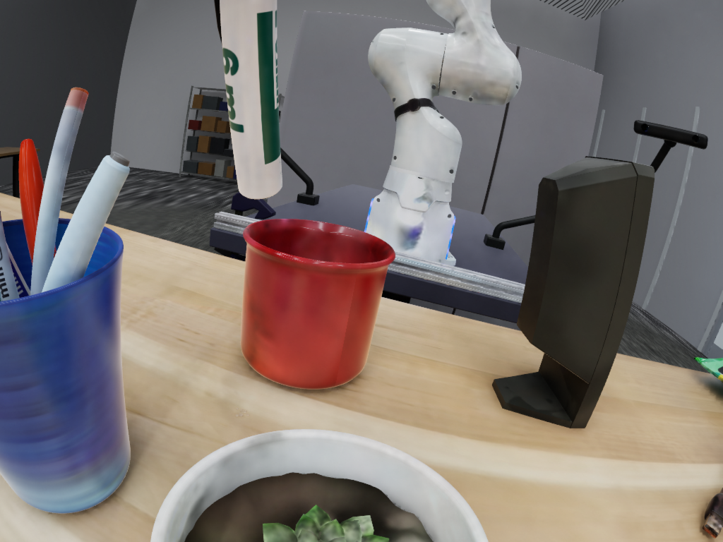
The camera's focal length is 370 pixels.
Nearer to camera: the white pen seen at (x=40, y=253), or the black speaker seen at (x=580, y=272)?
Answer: the white pen
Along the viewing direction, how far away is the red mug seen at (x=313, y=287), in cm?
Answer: about 17.9 centimeters
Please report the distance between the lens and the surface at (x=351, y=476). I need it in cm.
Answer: about 10.7 centimeters
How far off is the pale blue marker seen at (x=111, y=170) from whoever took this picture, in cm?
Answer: about 7.2 centimeters
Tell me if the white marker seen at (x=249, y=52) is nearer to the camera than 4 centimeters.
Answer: no
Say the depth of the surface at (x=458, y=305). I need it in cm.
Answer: about 56.5 centimeters
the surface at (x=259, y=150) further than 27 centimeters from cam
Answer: no
